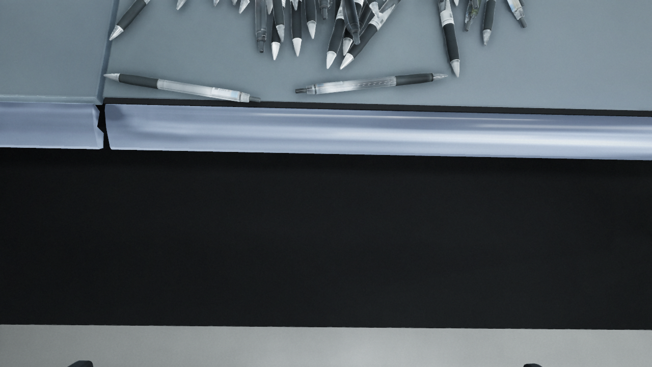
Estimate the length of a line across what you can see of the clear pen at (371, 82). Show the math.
True size ≈ 14.1 cm
Opposite edges: (295, 91), (447, 75)
Apparent size = sqrt((447 - 295)^2 + (91 - 75)^2) = 153 px
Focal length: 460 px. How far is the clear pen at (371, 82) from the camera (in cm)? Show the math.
Depth = focal length * true size / apparent size = 460 * 14.1 / 153 = 42.4 cm
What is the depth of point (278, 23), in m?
0.417
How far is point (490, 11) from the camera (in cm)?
44.1
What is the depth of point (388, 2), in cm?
43.8
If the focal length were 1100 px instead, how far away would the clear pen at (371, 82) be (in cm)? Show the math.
Depth = focal length * true size / apparent size = 1100 * 14.1 / 153 = 101.4 cm
